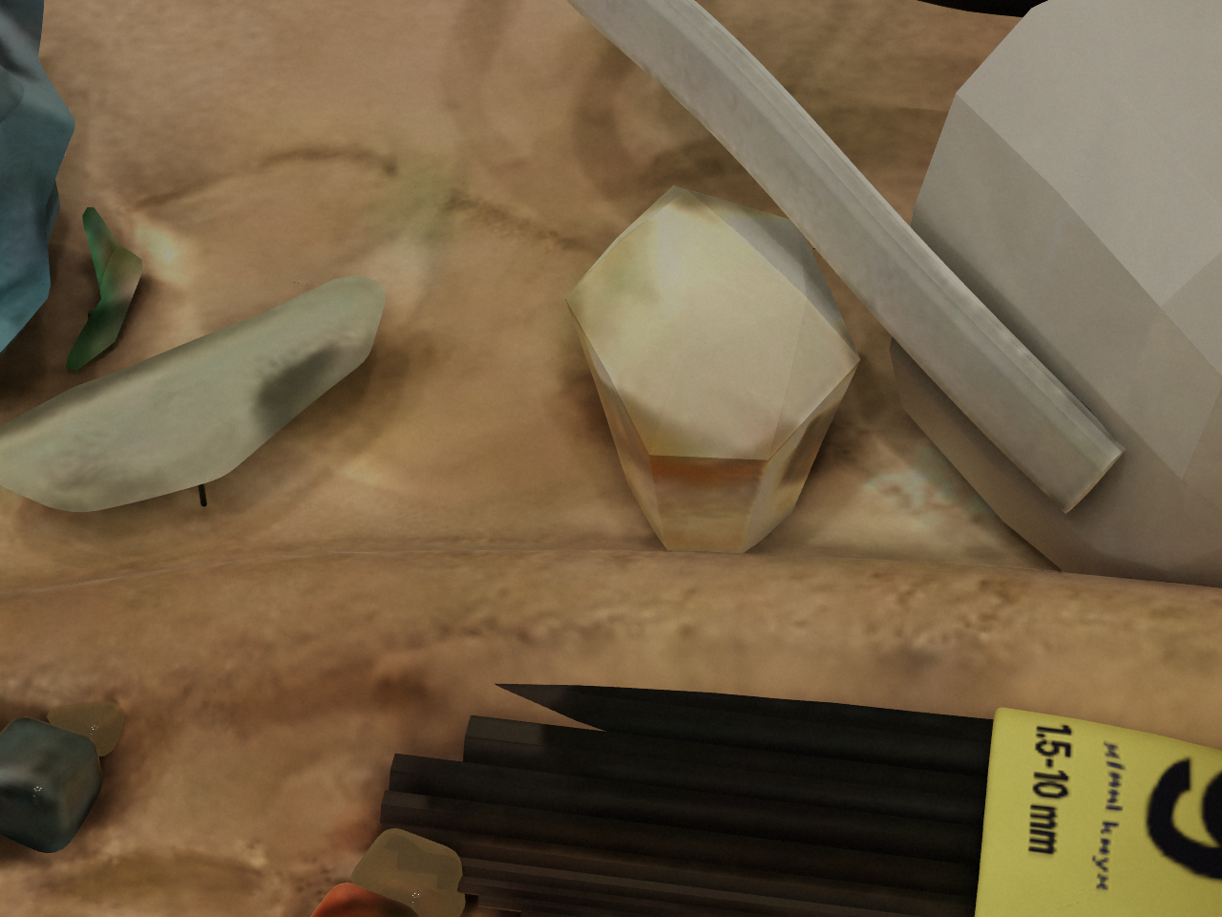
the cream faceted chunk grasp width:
38 mm
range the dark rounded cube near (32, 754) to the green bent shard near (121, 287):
113 mm
